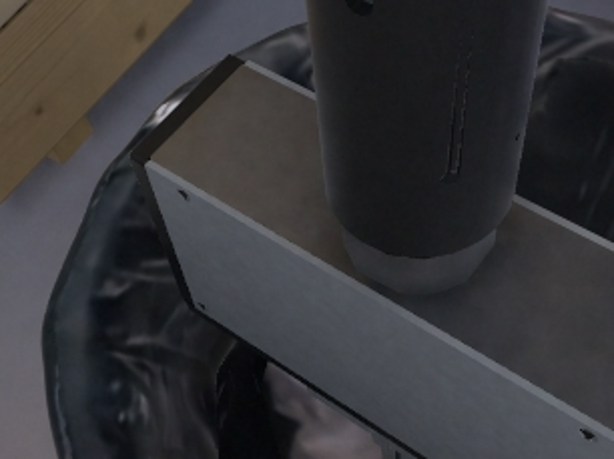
Distance between the surface at x=316, y=185 and the surface at x=564, y=393 please
(in inches)
3.1 inches

Is the separation between the surface at x=316, y=185 and the camera under 6.7 inches? Write 1 for yes and 0 for no.
0

Need to know if the surface at x=446, y=357 is further from the camera than the surface at x=53, y=347. Write 1 for yes and 0 for no.
0

I'd like to know which is nearer the camera: the surface at x=163, y=231 or the surface at x=564, y=393.
The surface at x=564, y=393

Who's farther from the camera here, the surface at x=526, y=429 or the surface at x=576, y=69?
The surface at x=576, y=69

what is distance between the surface at x=576, y=69 and the surface at x=163, y=231
(in inches)
6.1 inches

